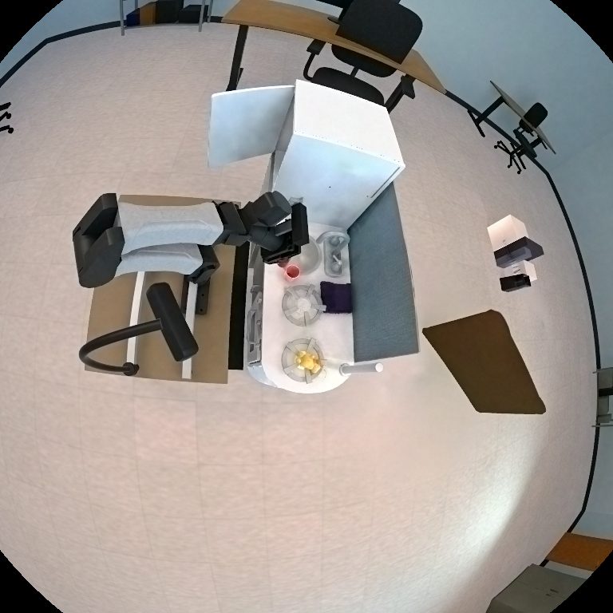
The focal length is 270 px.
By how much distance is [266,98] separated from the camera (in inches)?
24.14

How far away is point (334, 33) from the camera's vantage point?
3.524ft

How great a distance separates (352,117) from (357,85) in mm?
1196

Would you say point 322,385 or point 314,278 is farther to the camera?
point 314,278

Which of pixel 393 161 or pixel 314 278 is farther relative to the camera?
pixel 314 278

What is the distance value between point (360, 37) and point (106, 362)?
2.071 meters

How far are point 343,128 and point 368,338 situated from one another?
59.4 centimetres

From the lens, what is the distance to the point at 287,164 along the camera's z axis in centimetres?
63.6

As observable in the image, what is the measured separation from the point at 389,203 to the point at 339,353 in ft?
1.576

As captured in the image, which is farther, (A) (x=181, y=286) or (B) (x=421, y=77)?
(B) (x=421, y=77)

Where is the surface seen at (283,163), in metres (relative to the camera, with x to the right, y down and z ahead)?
(-0.059, -0.373, 0.633)

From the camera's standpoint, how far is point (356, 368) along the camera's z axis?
0.739m

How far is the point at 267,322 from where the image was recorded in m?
0.797

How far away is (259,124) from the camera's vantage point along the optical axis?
0.711m

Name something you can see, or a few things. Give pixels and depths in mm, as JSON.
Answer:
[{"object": "purple cloth", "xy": [334, 292], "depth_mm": 879}, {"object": "freezer door", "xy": [234, 132], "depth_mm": 695}]

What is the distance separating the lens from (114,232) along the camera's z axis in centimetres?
28.2

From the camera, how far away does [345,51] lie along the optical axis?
1170mm

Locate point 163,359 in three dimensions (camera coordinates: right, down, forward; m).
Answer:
(-0.354, 0.131, 0.595)
